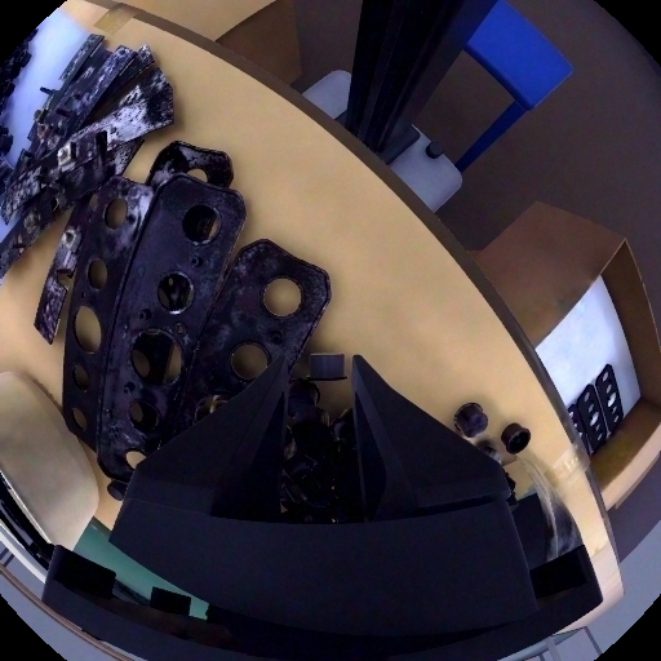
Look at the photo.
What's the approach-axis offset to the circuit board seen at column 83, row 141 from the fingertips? 6.2 cm
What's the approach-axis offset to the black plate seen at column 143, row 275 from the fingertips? 3.1 cm
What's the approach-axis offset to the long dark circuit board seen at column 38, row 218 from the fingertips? 5.2 cm
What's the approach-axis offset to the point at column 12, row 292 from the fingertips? 4.9 cm
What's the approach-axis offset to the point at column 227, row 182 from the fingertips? 5.8 cm
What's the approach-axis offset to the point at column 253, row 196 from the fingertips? 6.0 cm
